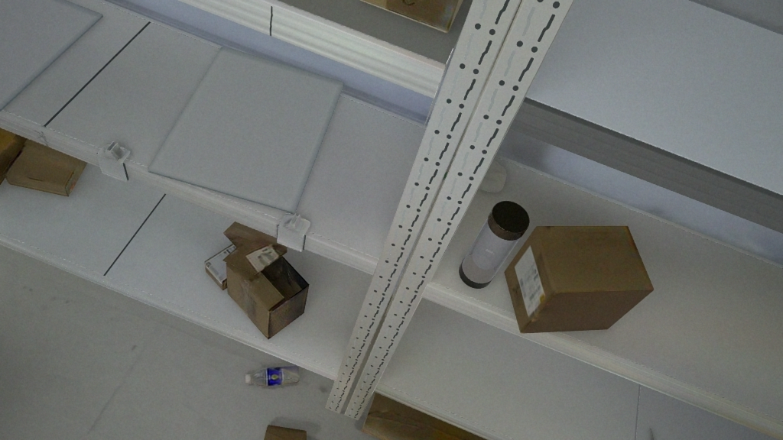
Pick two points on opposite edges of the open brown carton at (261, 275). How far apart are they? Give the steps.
Real span ~ 31.1 cm
Endpoints: (223, 232), (298, 317)
Span in the image = sqrt((298 - 223)**2 + (317 - 232)**2) = 113 px
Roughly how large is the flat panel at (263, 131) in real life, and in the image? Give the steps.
Real span ~ 29.6 cm
Endpoints: (183, 108), (319, 148)
Span in the image = sqrt((319 - 183)**2 + (148 - 108)**2) = 142 px
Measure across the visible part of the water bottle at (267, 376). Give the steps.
Real span ~ 14.8 cm
Endpoints: (250, 378), (299, 373)
Span in the image = sqrt((299 - 250)**2 + (378 - 373)**2) = 49 px
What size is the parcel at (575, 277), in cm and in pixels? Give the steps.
Real span ~ 25.4 cm
Endpoints: (506, 281), (648, 274)
Span in the image = sqrt((648 - 506)**2 + (281 - 274)**2) = 142 px
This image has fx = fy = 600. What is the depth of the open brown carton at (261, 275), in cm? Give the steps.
Depth = focal length * real span / span in the image = 600 * 31.1 / 113 = 165.1 cm
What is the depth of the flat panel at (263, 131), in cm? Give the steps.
Depth = focal length * real span / span in the image = 600 * 29.6 / 142 = 125.1 cm
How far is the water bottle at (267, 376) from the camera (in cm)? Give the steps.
Depth = focal length * real span / span in the image = 600 * 14.8 / 49 = 181.2 cm
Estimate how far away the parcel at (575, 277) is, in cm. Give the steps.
Depth = focal length * real span / span in the image = 600 * 25.4 / 142 = 107.3 cm
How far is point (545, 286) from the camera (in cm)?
101.6
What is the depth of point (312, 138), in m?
1.279
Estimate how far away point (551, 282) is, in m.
0.996
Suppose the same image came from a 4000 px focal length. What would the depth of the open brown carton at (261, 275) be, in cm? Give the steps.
Depth = focal length * real span / span in the image = 4000 * 31.1 / 113 = 1100.9 cm
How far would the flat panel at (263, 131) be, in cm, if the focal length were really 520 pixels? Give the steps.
Depth = focal length * real span / span in the image = 520 * 29.6 / 142 = 108.4 cm
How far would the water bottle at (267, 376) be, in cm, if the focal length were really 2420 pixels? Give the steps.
Depth = focal length * real span / span in the image = 2420 * 14.8 / 49 = 730.9 cm
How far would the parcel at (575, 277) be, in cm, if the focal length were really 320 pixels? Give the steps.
Depth = focal length * real span / span in the image = 320 * 25.4 / 142 = 57.2 cm
